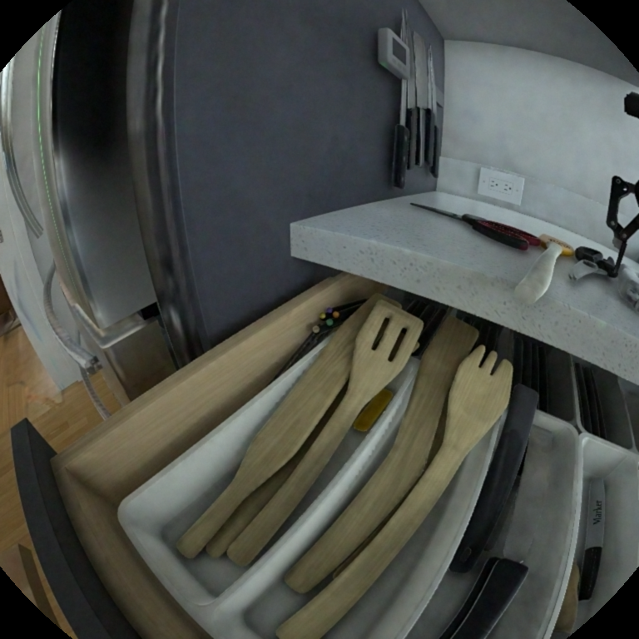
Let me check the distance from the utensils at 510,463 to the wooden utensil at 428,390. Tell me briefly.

9.9 cm or so.

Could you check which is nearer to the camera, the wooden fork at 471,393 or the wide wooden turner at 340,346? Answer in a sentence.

The wooden fork is in front.

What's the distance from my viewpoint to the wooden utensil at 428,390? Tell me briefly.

22.9 cm, roughly.

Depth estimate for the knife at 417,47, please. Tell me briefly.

Approximately 32.1 cm.

